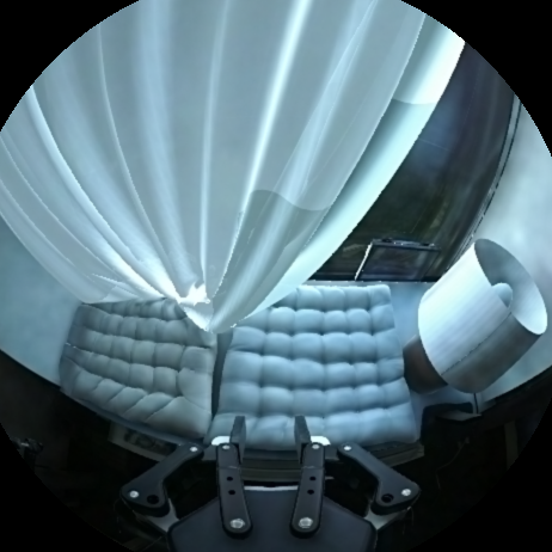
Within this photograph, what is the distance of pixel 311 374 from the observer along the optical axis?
1.291ft

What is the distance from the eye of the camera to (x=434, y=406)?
0.344m

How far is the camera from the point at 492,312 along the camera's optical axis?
0.181m

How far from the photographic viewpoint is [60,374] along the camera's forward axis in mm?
317

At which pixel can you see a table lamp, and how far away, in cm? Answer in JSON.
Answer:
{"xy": [503, 306], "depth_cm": 16.4}

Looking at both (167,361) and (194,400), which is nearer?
(194,400)

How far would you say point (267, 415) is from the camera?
0.347 metres

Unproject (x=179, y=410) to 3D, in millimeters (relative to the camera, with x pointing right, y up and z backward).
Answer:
(-188, -265, -327)

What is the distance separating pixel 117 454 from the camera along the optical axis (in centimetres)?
63.5

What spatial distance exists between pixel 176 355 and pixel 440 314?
1.765 feet

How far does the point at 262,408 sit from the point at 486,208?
2.611 ft

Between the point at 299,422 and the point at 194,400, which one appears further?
the point at 194,400

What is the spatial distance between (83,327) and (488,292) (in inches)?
35.37

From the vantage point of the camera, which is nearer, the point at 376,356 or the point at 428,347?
the point at 428,347

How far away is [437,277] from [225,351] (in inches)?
29.78

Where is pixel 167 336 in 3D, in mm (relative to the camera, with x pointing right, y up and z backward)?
(-256, -143, -441)

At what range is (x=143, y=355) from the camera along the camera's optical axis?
0.405 meters

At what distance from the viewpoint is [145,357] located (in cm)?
40.2
